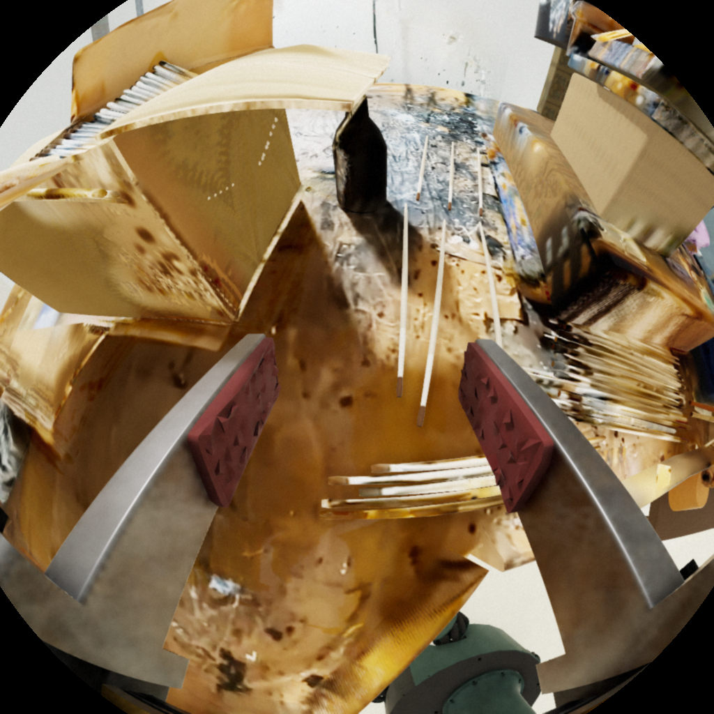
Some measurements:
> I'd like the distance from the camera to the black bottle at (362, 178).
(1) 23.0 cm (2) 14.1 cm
1
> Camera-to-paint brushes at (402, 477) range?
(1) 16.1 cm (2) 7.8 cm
1
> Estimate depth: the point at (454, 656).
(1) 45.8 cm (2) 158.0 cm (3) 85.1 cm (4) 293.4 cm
1
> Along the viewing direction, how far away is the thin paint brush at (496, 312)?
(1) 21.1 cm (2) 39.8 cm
1
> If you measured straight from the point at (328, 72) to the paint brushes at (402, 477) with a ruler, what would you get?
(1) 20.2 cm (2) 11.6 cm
1
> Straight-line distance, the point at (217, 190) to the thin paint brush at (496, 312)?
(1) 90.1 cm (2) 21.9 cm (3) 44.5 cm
2
